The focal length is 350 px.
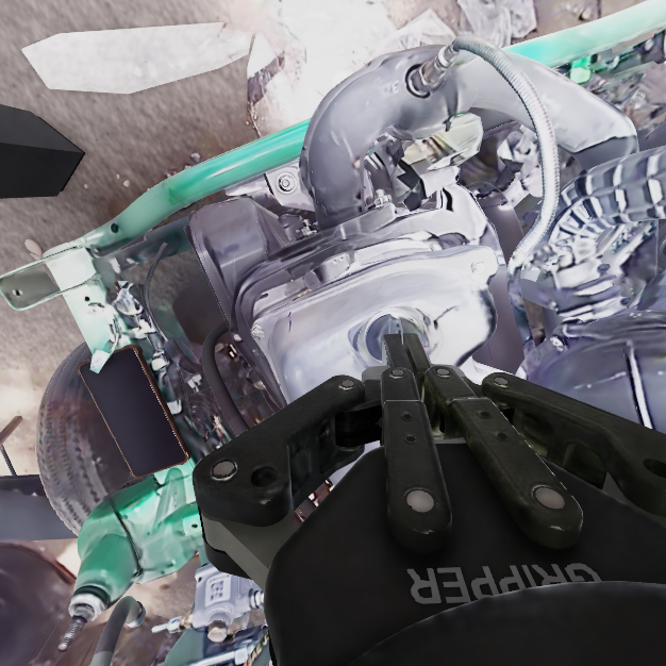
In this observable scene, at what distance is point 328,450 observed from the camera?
0.124 meters

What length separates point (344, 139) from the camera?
0.794ft

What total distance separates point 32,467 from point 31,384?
0.916ft

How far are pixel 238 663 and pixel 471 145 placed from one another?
1.840ft

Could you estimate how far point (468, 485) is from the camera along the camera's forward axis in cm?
8.2

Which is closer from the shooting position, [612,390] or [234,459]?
[234,459]

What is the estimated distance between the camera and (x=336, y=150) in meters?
0.243

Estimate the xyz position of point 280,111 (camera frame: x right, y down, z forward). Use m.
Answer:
(-0.103, -0.445, 0.681)

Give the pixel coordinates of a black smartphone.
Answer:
(151, 442)

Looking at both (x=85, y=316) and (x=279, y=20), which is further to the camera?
(x=279, y=20)

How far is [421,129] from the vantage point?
0.862ft

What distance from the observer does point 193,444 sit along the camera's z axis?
0.484 metres

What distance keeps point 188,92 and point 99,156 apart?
0.237 m

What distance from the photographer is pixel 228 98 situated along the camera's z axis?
692 millimetres

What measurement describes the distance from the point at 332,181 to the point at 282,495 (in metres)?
0.222

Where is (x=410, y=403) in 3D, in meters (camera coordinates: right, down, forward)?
(0.022, 0.019, 0.101)

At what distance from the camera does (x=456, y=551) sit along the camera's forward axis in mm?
68

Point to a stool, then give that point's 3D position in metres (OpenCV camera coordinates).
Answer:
[16,512], at (-0.711, 0.399, 0.864)

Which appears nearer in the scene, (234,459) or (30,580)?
(234,459)
